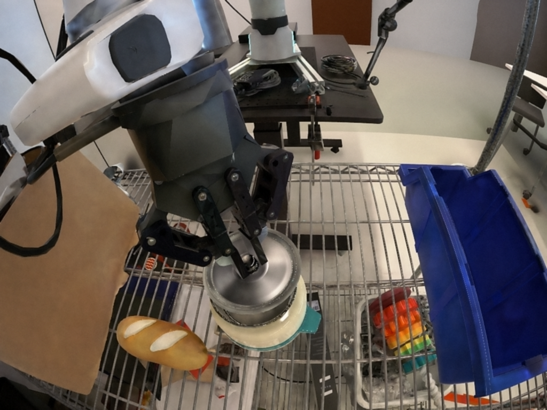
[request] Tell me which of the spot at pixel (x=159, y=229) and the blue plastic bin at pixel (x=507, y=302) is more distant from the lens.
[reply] blue plastic bin at pixel (x=507, y=302)
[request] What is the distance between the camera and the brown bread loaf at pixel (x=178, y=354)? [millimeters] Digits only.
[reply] 268
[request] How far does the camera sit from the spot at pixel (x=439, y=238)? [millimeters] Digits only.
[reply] 278
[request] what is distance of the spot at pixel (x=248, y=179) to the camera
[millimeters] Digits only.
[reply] 194
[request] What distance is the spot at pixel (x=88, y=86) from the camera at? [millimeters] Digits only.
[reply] 57
